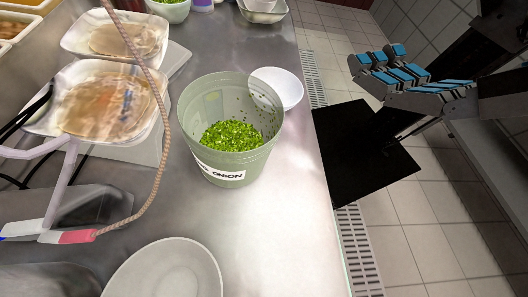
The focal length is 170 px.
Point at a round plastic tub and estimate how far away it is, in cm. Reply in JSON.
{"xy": [233, 151], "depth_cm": 25.7}
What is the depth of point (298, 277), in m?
0.22
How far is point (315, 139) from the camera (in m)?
0.34
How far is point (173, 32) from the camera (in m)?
0.43
